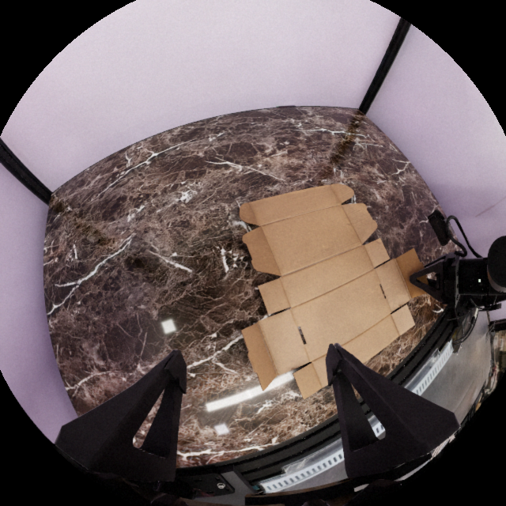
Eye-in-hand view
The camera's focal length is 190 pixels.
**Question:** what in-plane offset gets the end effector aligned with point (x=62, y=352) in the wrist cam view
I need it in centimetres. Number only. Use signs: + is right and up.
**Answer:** [-37.7, -17.3]

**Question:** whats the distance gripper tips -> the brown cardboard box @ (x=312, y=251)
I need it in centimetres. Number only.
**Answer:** 24.1

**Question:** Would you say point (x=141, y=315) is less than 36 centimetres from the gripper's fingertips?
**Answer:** yes

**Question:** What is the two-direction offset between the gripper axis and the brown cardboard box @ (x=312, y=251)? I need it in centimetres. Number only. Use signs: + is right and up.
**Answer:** [10.1, -3.3]

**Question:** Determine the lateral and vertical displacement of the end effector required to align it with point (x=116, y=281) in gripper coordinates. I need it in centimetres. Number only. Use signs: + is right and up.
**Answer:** [-23.0, -6.4]

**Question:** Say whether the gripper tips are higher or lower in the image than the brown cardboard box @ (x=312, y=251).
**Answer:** lower

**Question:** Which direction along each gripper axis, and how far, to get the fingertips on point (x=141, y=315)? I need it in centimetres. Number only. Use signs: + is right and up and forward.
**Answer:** [-17.2, -10.3, 13.4]

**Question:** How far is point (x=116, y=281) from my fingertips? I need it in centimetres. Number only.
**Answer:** 29.1

